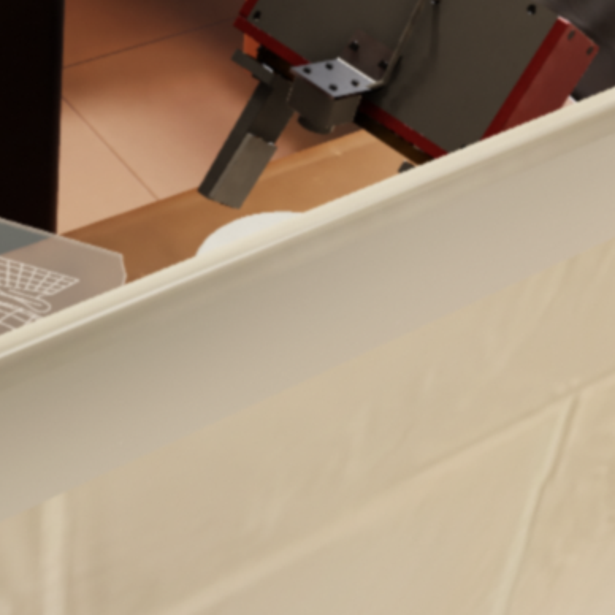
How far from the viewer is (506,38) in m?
0.801

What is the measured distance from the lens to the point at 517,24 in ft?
2.624

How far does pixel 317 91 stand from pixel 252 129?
69 mm

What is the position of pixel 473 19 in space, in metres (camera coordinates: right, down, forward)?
(0.074, -0.129, 0.810)

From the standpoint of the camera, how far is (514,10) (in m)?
0.801

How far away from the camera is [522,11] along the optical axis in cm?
80.0

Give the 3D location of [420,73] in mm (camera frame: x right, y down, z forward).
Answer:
(51, -106, 818)

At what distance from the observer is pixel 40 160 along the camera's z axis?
49.72 inches

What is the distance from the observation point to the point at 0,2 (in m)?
1.153

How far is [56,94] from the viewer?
123.4 cm

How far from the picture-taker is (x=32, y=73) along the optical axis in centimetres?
120.7

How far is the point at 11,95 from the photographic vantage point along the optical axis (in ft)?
3.966

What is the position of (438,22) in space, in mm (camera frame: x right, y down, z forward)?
(59, -128, 817)

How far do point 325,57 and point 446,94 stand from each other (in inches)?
2.55
